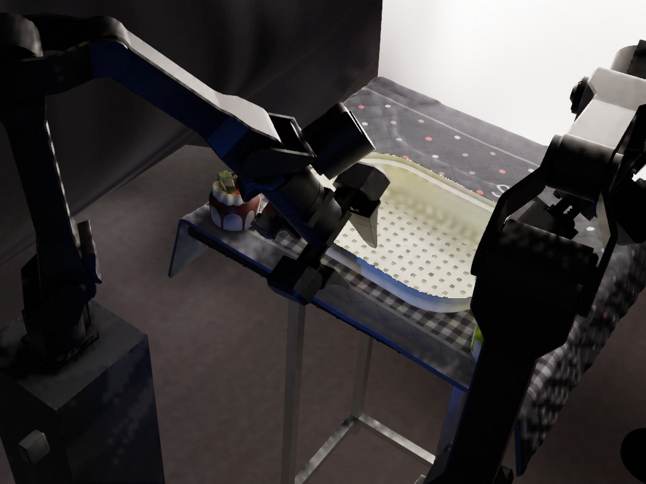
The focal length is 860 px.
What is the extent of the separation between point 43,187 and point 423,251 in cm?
50.5

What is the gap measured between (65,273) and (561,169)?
0.53 metres

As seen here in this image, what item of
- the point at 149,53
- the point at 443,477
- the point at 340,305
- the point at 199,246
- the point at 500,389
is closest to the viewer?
the point at 500,389

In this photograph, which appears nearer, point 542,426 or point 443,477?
point 443,477

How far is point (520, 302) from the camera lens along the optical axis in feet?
1.88

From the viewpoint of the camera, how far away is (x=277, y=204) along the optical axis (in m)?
0.94

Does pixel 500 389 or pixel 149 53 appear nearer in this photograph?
pixel 500 389

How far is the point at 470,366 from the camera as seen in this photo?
1.00 m

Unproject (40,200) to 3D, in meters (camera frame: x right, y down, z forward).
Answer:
(-0.276, -0.041, 0.839)

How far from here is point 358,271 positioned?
107.5 centimetres

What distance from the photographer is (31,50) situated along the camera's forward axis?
28.65 inches

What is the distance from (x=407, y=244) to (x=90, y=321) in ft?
1.36

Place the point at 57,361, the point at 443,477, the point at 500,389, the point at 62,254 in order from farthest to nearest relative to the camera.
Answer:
the point at 57,361
the point at 62,254
the point at 443,477
the point at 500,389

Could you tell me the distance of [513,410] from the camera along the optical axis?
2.080ft

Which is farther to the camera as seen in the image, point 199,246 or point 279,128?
point 199,246

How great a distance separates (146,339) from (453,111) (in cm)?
65.8

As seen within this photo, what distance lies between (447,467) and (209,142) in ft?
1.27

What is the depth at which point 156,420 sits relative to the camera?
112.5 cm

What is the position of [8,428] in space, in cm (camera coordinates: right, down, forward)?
(-38.8, 23.1, 105.9)

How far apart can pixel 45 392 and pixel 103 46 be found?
16.01 inches

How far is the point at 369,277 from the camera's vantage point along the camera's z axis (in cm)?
106.4

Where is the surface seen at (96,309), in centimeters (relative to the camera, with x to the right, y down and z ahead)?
(-27.4, 8.2, 104.2)

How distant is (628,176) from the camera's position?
85.8 cm
